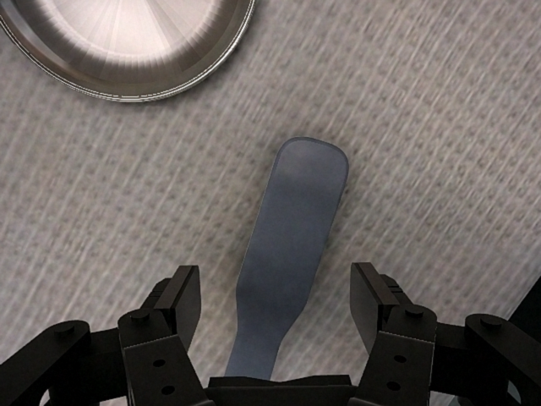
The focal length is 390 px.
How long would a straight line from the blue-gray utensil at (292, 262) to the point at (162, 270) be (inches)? Roughly 3.3 inches
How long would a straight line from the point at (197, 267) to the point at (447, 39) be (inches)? Roughly 7.2 inches
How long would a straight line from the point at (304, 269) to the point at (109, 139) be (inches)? Roughly 5.2 inches
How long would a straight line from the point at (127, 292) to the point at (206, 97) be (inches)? Roughly 5.0 inches
